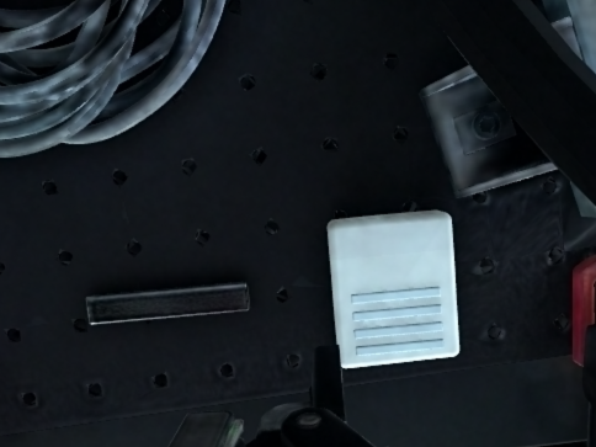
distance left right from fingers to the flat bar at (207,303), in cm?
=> That's 8.1 cm to the left.
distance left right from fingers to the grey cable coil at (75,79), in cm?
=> That's 11.4 cm to the left.
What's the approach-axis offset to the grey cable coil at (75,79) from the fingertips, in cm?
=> Looks like 4.2 cm.
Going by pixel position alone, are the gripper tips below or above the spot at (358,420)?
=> The gripper tips appear above the spot at (358,420) in the frame.
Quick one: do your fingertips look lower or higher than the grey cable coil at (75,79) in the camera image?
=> The fingertips are lower in the camera image.
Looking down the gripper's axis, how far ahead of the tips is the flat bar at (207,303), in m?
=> Around 0.050 m to go.
